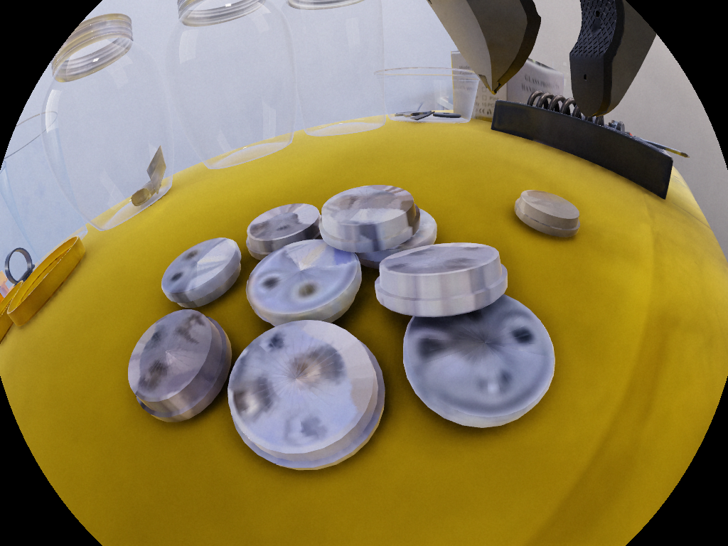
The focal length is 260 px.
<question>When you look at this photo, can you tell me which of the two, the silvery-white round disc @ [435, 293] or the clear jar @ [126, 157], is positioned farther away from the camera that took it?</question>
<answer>the clear jar</answer>
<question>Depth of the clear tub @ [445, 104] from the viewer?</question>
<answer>23.1 cm</answer>
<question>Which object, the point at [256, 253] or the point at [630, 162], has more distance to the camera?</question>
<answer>the point at [630, 162]</answer>
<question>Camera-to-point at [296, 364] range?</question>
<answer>3.7 cm</answer>
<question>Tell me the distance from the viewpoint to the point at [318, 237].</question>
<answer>7.3 cm</answer>
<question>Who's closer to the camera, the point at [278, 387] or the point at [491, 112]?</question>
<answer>the point at [278, 387]</answer>
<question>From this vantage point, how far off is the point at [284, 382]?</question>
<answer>3.5 cm</answer>
